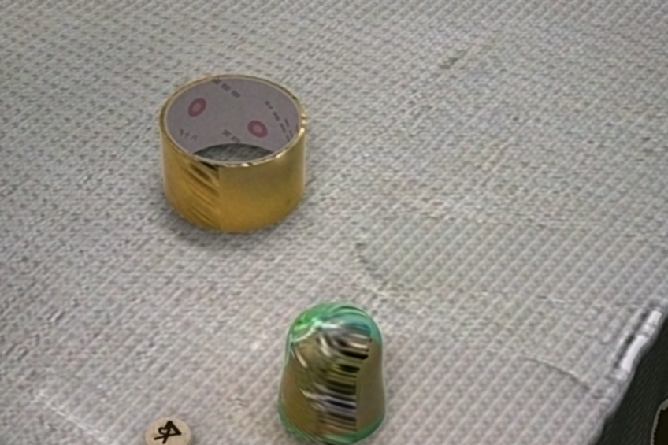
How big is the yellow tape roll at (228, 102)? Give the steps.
Physical size ≈ 10.0 cm
Opposite edges: (232, 74), (232, 231)
Size in pixels = 231 − 74 = 157 px
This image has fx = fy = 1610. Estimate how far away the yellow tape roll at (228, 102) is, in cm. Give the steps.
Distance from the camera = focal length × physical size ÷ size in pixels = 1610 × 10.0 ÷ 157 = 102.5 cm
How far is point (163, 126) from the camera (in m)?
0.945
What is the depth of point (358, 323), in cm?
82.8
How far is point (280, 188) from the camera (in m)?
0.952
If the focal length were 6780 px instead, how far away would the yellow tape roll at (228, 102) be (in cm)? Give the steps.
Distance from the camera = focal length × physical size ÷ size in pixels = 6780 × 10.0 ÷ 157 = 431.8 cm
